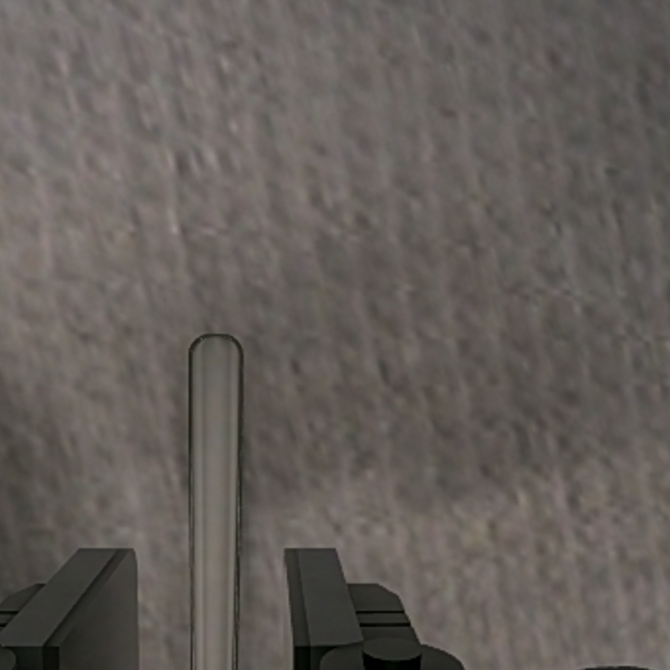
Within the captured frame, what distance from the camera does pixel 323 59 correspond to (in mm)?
165

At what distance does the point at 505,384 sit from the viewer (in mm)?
169

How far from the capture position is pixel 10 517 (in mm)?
164

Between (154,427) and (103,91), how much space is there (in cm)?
6.2

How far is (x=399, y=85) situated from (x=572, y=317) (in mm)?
53

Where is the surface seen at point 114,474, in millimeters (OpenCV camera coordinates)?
(-41, 26, 165)

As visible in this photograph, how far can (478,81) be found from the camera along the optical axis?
0.17 m

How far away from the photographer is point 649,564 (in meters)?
0.17

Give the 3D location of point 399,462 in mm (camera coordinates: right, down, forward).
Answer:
(12, 24, 168)

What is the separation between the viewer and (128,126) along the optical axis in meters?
0.16

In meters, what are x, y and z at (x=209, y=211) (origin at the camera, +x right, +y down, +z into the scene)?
(-0.023, -0.023, 0.165)

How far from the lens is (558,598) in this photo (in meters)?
0.17

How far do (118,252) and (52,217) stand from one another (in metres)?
0.01

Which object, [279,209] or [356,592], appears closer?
[356,592]

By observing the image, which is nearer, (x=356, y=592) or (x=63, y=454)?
(x=356, y=592)

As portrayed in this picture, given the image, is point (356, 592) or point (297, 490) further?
point (297, 490)

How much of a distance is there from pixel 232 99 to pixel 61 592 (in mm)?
99

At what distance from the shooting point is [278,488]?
6.57 inches

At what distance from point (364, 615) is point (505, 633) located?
0.08 metres

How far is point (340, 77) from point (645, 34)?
0.182 ft

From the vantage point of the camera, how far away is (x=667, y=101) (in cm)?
16.9
